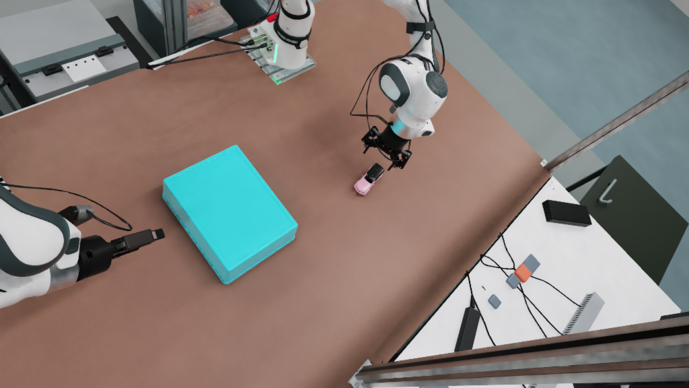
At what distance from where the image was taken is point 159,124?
122.5 centimetres

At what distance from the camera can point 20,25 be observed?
1.66 metres

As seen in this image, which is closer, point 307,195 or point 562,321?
point 307,195

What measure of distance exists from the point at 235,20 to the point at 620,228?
2464 millimetres

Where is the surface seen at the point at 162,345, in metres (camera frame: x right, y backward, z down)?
(-0.449, -0.979, 0.373)

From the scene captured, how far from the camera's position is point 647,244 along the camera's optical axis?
213.8 cm

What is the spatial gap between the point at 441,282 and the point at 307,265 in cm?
45.0

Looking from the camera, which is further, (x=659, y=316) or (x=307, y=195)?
(x=659, y=316)

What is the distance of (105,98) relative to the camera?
1.21 meters

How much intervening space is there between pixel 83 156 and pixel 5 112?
1.636ft

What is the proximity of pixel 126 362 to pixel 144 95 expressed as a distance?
784 mm

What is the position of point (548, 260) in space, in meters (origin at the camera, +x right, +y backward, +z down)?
(0.768, -1.491, 0.249)

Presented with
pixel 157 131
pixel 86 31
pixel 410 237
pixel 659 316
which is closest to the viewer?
pixel 157 131

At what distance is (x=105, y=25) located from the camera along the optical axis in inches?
70.30

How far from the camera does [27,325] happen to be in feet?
2.99

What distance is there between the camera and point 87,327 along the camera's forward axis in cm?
94.7

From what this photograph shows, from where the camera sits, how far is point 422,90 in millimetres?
952
